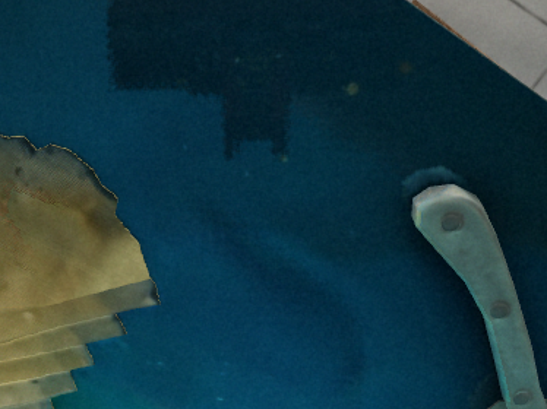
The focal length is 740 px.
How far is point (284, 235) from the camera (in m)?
0.245
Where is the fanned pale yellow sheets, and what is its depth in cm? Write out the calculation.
Position in the image: (27, 215)
Edges: (14, 136), (67, 300)
Size in the image = √((67 - 14)² + (300 - 136)²) = 172 px
Real size ≈ 6.0 cm
Distance from the camera = focal length × real size / size in the image = 740 × 6.0 / 172 = 25.8 cm
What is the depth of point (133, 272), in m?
0.250
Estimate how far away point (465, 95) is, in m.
0.224
